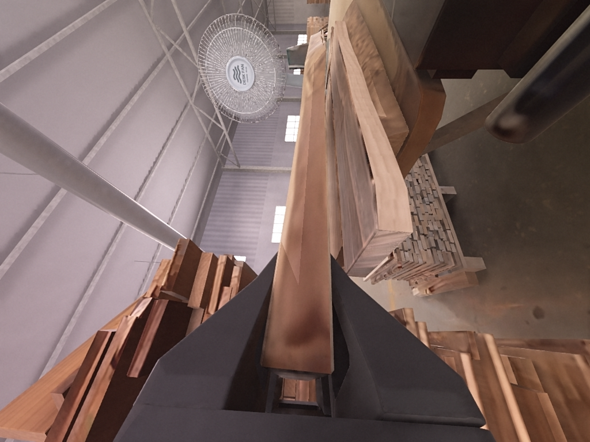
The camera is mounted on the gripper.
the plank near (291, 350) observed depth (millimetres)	58
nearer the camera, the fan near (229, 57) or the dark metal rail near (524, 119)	dark metal rail
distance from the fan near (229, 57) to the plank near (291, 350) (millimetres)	950
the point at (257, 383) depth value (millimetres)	64
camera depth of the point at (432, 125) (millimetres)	151
